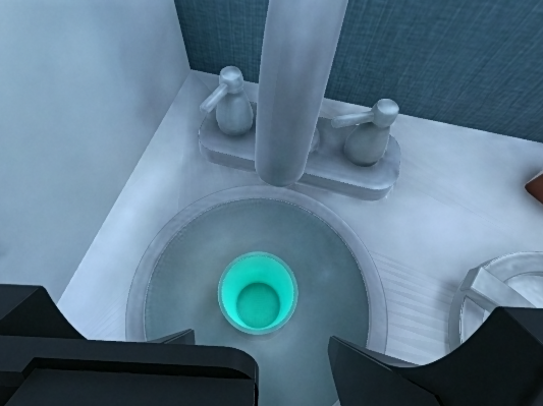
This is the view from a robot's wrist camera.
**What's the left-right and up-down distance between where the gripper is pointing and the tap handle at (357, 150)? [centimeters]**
Pointing the fingers straight at the tap handle at (357, 150) calls for a shift of 6.3 centimetres to the right and 8.4 centimetres up.

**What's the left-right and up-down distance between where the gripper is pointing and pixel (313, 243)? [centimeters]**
Pointing the fingers straight at pixel (313, 243) calls for a shift of 3.9 centimetres to the right and 1.0 centimetres up.

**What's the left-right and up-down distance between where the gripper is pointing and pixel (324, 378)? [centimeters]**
Pointing the fingers straight at pixel (324, 378) calls for a shift of 4.0 centimetres to the right and 4.6 centimetres down.

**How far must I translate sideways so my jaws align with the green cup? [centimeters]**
The off-center distance of the green cup from the gripper centerline is 0.7 centimetres to the left.

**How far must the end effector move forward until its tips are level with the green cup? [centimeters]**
Along the tool axis, the green cup sits beyond the tool tip by 7.8 centimetres.

